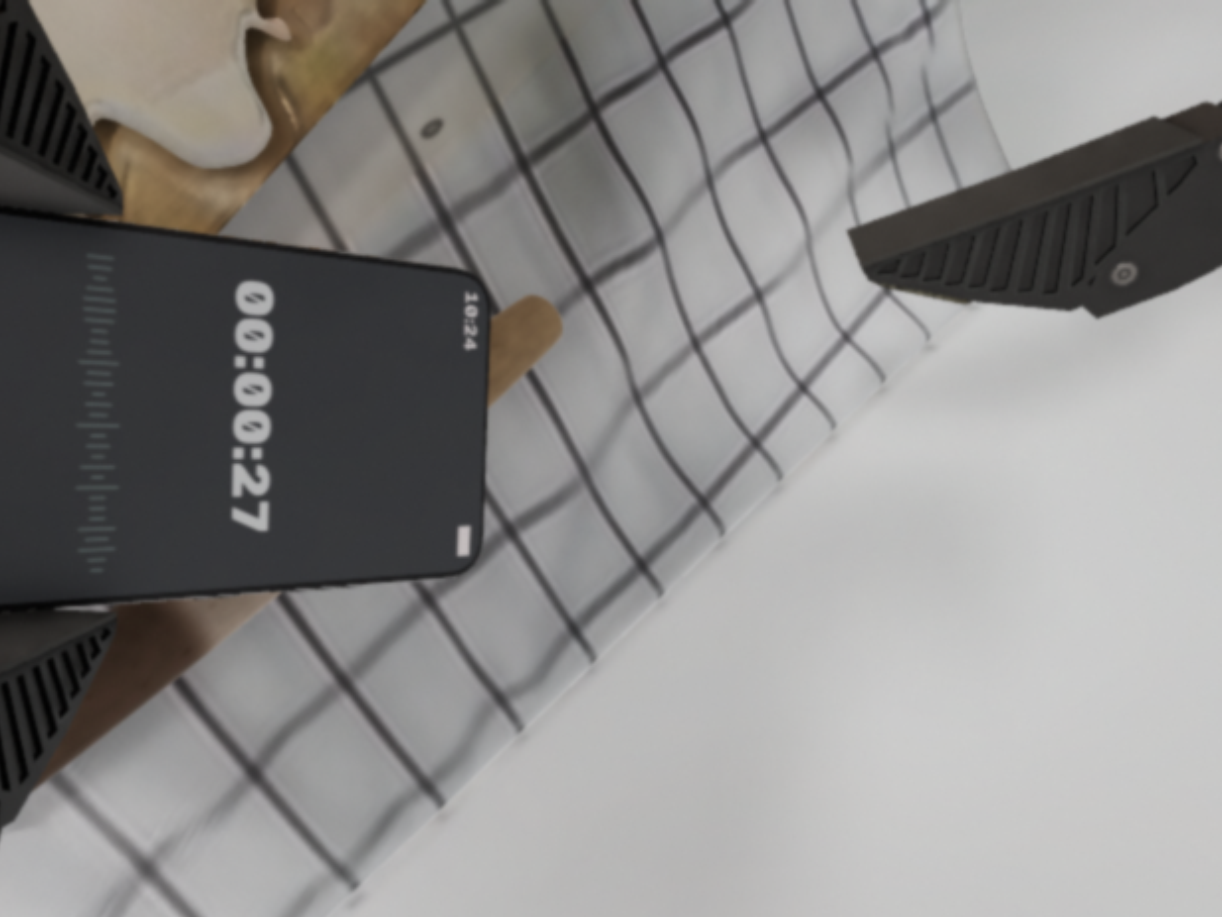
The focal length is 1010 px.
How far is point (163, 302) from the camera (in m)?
0.200
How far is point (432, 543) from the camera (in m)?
0.241
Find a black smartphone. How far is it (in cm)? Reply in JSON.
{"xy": [300, 452], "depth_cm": 21.9}
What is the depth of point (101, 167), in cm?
18.0
